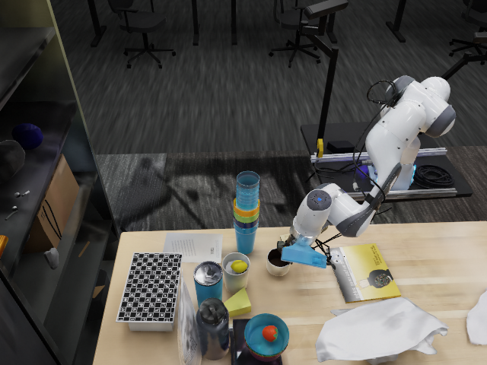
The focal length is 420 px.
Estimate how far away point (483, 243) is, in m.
1.577
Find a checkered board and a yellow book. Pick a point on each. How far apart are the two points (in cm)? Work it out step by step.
Checkered board: at (156, 289), depth ≈ 127.8 cm
Yellow book: at (362, 265), depth ≈ 147.5 cm
Difference in the image plane ≈ 69.0 cm
Depth difference = 147.5 - 127.8 = 19.7 cm
Straight-line distance = √(difference in the image plane² + depth difference²) = √(69.0² + 19.7²) = 71.8 cm
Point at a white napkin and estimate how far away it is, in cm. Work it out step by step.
Location: (378, 325)
Edges: (315, 343), (441, 321)
Size in pixels = √((441 - 315)² + (343 - 321)²) = 128 px
Physical size ≈ 37.2 cm
Distance = focal length × physical size / size in pixels = 420 × 37.2 / 128 = 122.1 cm
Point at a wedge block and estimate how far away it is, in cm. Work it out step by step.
Location: (240, 305)
Edges: (234, 295), (241, 313)
Size in pixels = √((241 - 234)² + (313 - 295)²) = 19 px
Physical size ≈ 6.2 cm
Distance = focal length × physical size / size in pixels = 420 × 6.2 / 19 = 137.1 cm
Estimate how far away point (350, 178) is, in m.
1.807
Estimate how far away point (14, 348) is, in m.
1.229
